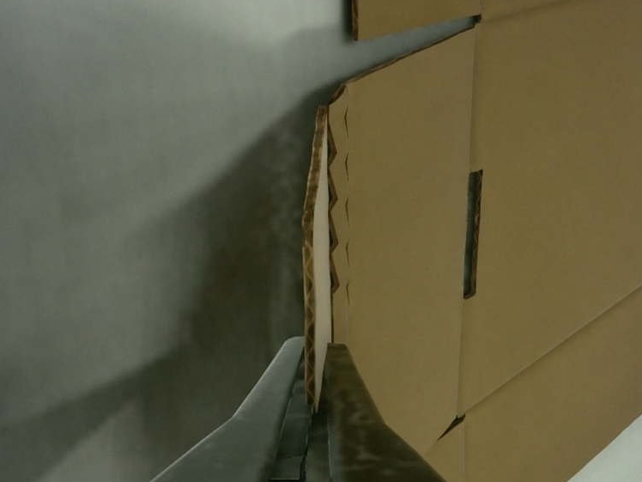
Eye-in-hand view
**Which one is farther, camera-wise: the surface at x=259, y=323 or the surface at x=271, y=376?**
Between the surface at x=271, y=376 and the surface at x=259, y=323, the one that lies farther from the camera is the surface at x=259, y=323.

**Between the surface at x=259, y=323 and the surface at x=399, y=46, how far is it?**
Measured in 3D, the distance from the surface at x=399, y=46 to the surface at x=259, y=323 is 2.2 inches.

**Camera-to-surface at x=399, y=46 range?**
The surface at x=399, y=46 lies at roughly 7.0 inches from the camera.

**From the camera, how far is the surface at x=558, y=45?**
The surface at x=558, y=45 is at a depth of 8.4 inches.

**Depth reading at the surface at x=462, y=203?**
The depth at the surface at x=462, y=203 is 7.9 inches.

**Estimate the real-world distance between the surface at x=271, y=376 and the surface at x=434, y=137.**
A string stretched from the surface at x=271, y=376 to the surface at x=434, y=137 would measure 2.9 inches.

**Please tell me the depth of the surface at x=275, y=134 as seen from the camera.**
From the viewpoint of this photo, the surface at x=275, y=134 is 6.4 inches away.

**depth of the surface at x=434, y=137**
The estimated depth of the surface at x=434, y=137 from the camera is 7.2 inches.

